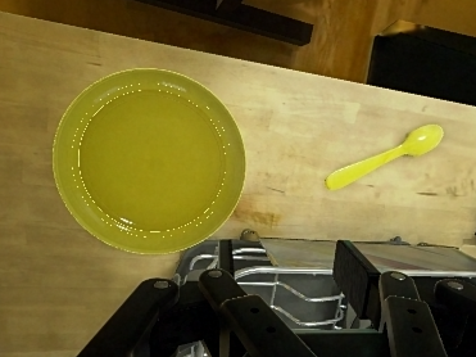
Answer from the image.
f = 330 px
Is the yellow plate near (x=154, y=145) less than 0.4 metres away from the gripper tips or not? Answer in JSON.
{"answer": true}
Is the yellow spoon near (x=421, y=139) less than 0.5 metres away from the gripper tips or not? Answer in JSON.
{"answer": true}
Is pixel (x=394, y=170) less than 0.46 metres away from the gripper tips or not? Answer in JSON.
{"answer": true}
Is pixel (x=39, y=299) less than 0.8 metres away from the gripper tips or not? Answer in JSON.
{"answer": true}
